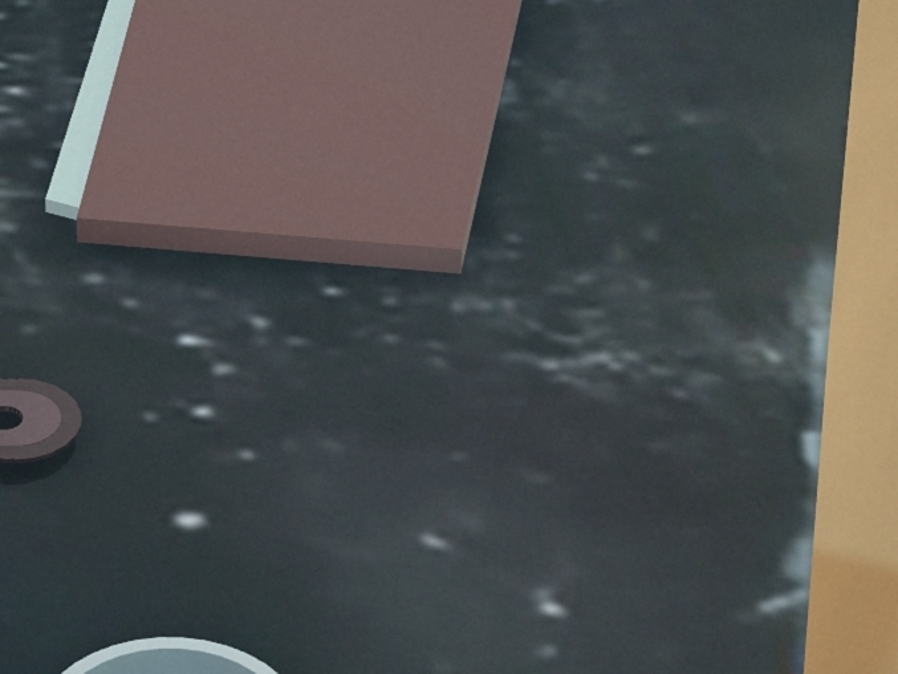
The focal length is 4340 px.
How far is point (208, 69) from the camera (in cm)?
55.9
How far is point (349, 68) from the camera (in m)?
0.56
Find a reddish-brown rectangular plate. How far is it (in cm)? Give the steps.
Position in the image: (238, 85)
Edges: (87, 67), (498, 101)
Size in pixels = sqrt((498 - 87)**2 + (101 - 67)**2) = 412 px
Real size ~ 5.3 cm
Depth = focal length * real size / size in pixels = 4340 * 5.3 / 412 = 55.8 cm
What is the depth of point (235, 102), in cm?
55.3
